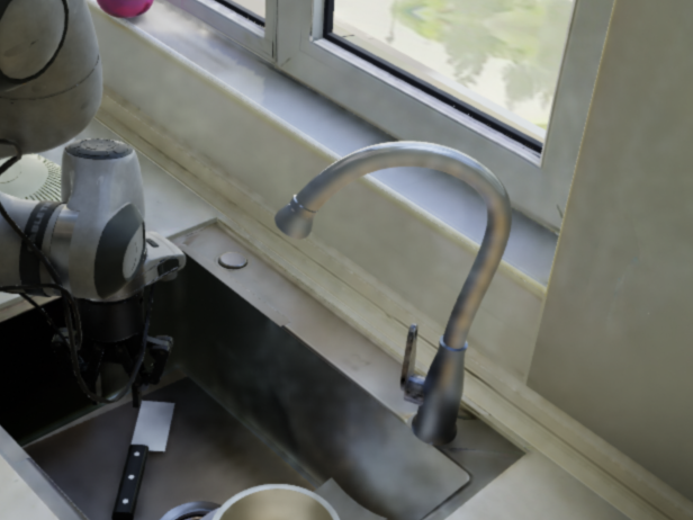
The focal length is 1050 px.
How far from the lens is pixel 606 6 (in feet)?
3.485

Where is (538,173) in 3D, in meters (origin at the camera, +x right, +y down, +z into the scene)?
(0.225, -0.101, 1.217)

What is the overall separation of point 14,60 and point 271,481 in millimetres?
833

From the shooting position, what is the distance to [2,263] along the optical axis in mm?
1070

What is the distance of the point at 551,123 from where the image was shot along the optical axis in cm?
117.4

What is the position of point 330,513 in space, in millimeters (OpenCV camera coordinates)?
(-19, 299, 1244)

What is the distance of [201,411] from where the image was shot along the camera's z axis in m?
1.525

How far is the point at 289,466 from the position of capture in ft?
4.759

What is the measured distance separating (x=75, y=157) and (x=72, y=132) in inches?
7.69

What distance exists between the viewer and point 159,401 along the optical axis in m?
1.536

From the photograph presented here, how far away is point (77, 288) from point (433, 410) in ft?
1.337

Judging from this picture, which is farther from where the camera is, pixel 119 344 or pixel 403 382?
pixel 119 344

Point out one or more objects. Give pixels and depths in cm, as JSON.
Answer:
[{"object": "grey tap", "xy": [438, 414], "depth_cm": 118.5}, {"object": "black handled cleaver", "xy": [153, 417], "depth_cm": 149.5}]

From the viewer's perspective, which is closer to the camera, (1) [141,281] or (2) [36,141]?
(2) [36,141]

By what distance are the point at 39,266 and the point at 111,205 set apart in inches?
3.69

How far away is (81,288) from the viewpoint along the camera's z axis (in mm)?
1080

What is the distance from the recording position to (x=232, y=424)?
1507mm

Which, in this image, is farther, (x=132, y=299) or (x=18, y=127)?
(x=132, y=299)
